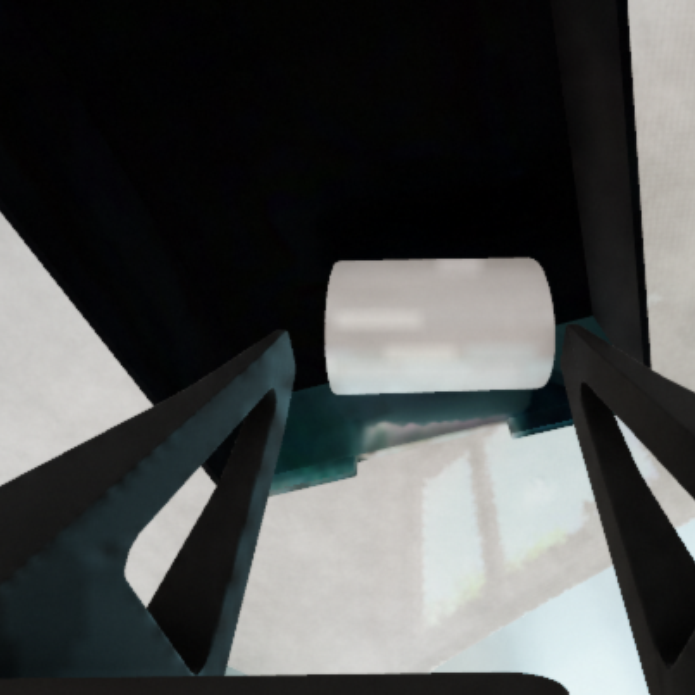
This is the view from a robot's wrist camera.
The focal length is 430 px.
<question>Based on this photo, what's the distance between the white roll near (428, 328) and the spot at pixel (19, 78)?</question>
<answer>about 11.1 cm</answer>
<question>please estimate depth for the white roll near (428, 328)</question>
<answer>about 11.0 cm</answer>
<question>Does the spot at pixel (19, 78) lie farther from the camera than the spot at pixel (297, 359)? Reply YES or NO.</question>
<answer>NO</answer>
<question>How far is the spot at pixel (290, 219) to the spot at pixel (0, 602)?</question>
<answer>about 10.0 cm</answer>
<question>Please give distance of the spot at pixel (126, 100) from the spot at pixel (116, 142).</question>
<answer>about 1.2 cm</answer>
